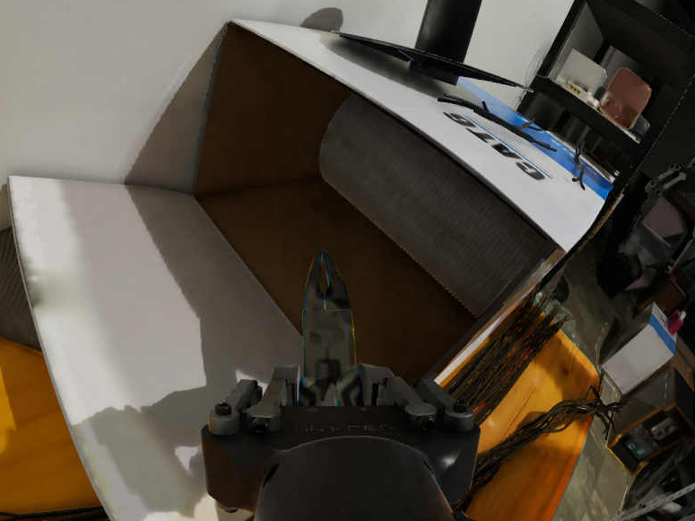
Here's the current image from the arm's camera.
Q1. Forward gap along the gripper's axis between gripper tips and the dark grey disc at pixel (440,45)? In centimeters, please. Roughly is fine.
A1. 11

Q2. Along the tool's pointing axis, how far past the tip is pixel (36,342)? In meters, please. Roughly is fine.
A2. 0.04

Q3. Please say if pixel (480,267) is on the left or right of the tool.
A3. right

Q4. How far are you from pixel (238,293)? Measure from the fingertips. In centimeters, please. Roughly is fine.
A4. 16

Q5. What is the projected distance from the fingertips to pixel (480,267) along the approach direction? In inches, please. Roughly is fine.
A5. 6

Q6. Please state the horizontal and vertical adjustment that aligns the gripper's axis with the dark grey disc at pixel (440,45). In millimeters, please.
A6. right by 123 and up by 288

